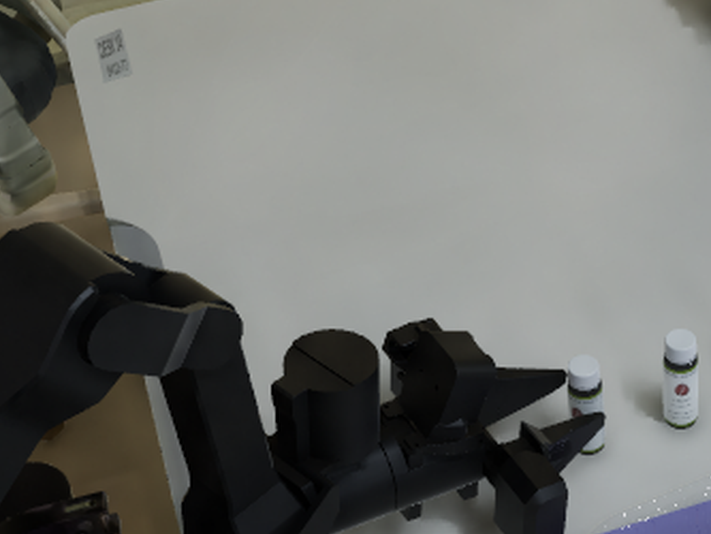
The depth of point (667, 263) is 1.3 meters.
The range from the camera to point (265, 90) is 1.5 meters.
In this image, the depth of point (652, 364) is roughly 1.2 meters.
